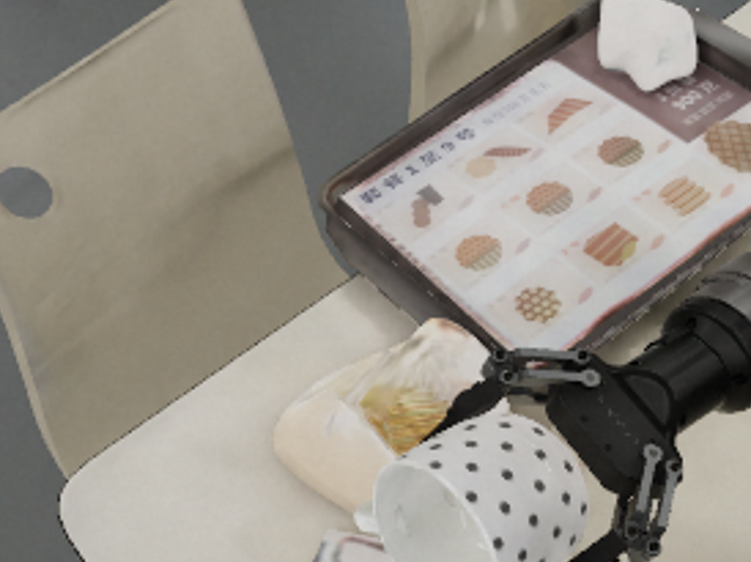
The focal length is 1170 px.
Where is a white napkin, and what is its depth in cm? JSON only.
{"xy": [661, 45], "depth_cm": 108.9}
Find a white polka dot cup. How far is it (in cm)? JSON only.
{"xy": [472, 478], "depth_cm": 56.7}
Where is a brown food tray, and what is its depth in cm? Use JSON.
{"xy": [357, 248], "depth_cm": 100.7}
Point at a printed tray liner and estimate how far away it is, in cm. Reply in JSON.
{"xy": [552, 231], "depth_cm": 100.8}
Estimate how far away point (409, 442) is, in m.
0.871
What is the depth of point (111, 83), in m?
1.089
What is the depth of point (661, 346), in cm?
66.1
